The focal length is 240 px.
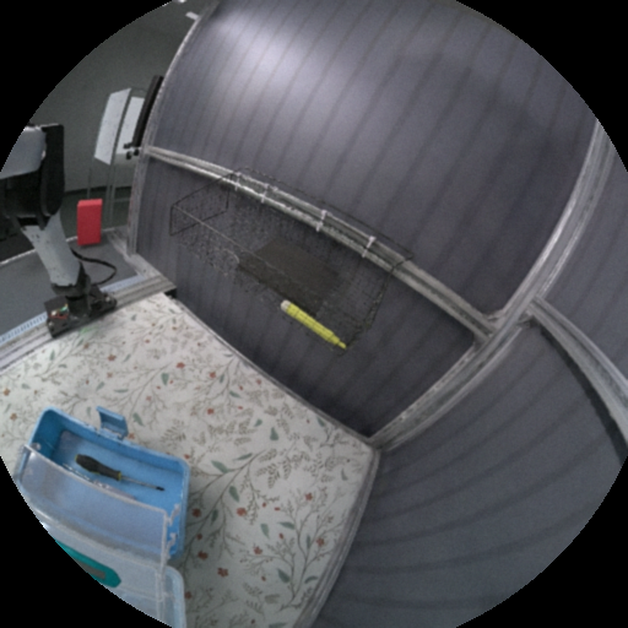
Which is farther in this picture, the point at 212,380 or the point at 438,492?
the point at 212,380

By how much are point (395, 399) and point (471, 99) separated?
1.983 ft

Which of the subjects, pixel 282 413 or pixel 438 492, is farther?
pixel 282 413

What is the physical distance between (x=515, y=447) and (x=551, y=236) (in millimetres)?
329

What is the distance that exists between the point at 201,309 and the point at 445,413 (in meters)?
0.67

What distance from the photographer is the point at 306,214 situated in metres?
0.39

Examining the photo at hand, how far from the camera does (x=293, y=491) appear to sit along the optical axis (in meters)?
0.35

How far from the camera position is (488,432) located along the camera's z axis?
0.805 ft

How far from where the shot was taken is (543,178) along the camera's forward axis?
0.21 meters

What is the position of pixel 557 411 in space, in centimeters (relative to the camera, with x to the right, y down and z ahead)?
(27.0, 10.8, 14.6)

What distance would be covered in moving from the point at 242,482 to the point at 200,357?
29.2 centimetres

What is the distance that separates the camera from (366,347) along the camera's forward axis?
18.13 inches

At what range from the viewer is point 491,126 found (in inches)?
8.48

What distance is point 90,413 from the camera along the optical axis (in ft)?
0.87

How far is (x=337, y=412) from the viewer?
56.3cm

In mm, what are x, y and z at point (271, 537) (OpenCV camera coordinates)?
(-69, 365, 260)

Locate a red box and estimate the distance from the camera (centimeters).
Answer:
(87, 227), 53.8 centimeters

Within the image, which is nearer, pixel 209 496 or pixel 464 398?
pixel 209 496
